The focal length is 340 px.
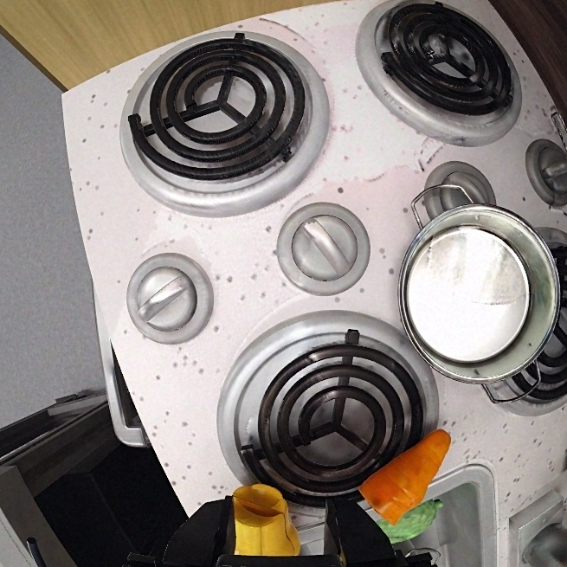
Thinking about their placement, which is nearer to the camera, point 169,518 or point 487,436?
point 487,436

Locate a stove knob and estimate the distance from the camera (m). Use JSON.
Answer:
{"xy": [155, 303], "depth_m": 0.176}

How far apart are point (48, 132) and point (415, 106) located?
999 mm

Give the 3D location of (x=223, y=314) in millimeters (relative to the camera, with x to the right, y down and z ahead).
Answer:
(-35, 18, 200)

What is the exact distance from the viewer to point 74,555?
12.96 inches

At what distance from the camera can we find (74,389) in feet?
2.446

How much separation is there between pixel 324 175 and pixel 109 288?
152 millimetres

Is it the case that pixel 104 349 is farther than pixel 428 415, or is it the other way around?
pixel 104 349

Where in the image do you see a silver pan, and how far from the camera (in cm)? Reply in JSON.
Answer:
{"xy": [457, 309], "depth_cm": 19.0}

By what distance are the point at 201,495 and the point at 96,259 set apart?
172mm

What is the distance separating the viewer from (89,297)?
75.0 cm

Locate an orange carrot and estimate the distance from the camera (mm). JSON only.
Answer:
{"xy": [389, 486], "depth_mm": 154}

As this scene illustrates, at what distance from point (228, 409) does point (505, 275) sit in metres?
0.185

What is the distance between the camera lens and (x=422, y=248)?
197 millimetres

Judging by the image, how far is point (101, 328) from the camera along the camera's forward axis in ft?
0.966

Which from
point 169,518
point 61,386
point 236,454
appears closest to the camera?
point 236,454

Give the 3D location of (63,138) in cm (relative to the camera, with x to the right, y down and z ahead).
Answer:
(-60.7, -39.8, 75.8)

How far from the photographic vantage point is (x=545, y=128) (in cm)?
20.4

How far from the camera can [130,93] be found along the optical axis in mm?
190

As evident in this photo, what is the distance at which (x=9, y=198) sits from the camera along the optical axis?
754 mm
